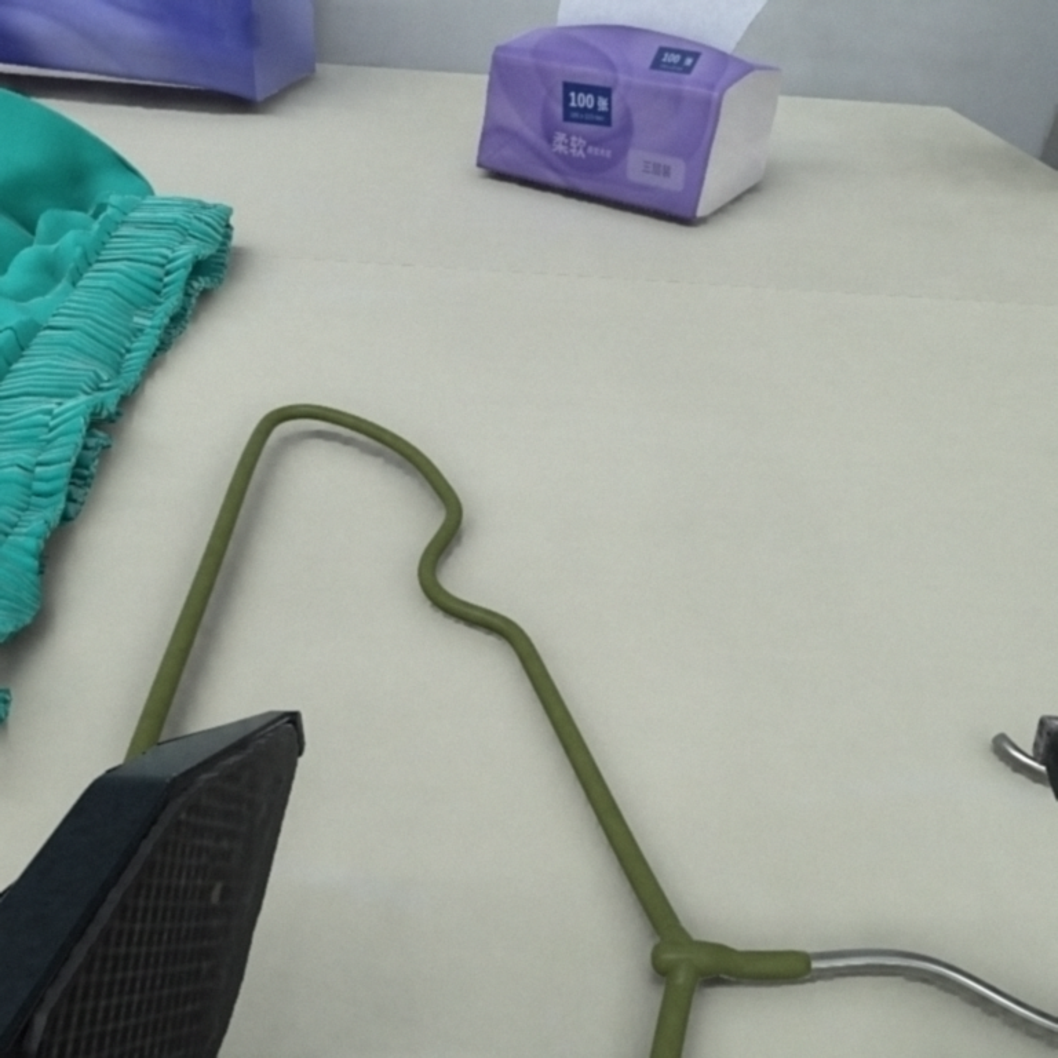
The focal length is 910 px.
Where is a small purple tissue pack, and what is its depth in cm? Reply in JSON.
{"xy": [655, 127], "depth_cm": 40.4}
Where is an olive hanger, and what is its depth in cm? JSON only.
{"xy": [675, 959], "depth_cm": 12.7}
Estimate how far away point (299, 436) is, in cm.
24.6
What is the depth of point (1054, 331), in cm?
34.0
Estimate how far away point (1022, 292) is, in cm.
37.1
